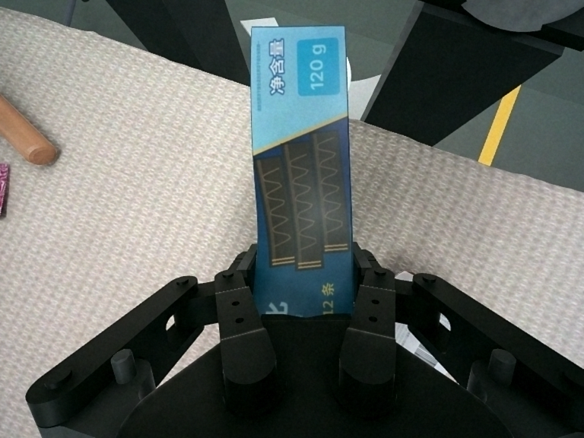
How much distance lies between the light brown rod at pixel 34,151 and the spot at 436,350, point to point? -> 13.6 in
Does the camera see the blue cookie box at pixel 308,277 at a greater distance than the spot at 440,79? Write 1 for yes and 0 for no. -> 0
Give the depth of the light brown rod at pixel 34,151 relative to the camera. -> 9.2 in
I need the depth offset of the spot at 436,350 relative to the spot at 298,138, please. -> -1.3 in
